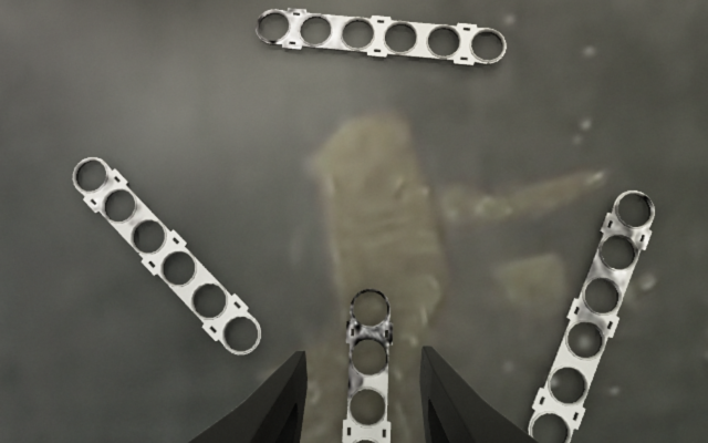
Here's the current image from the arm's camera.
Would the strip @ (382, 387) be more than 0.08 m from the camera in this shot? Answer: yes
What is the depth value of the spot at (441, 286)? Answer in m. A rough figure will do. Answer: Looks like 0.15 m.
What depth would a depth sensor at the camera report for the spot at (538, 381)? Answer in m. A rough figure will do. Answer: Around 0.14 m.
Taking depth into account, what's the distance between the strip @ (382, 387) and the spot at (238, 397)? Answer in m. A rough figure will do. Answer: 0.06 m or so.
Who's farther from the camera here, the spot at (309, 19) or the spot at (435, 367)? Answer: The spot at (309, 19) is more distant.
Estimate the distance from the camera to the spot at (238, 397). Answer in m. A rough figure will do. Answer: It's about 0.15 m away.
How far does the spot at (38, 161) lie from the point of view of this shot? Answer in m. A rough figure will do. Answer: It's about 0.16 m away.
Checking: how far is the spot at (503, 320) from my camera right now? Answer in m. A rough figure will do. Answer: Around 0.15 m.
